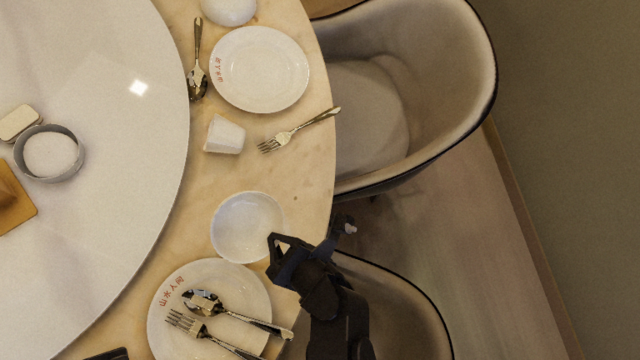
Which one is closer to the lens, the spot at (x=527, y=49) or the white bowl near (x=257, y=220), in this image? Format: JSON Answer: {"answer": "white bowl near (x=257, y=220)"}
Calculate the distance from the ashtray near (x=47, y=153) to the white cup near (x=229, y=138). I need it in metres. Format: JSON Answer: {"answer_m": 0.302}
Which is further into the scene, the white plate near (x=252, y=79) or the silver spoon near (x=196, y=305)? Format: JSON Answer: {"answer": "white plate"}
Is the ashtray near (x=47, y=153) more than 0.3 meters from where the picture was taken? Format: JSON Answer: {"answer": true}
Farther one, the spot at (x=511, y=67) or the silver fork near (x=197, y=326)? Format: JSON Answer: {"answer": "spot at (x=511, y=67)"}
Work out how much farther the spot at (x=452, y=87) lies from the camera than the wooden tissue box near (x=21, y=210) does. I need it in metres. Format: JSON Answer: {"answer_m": 0.421}
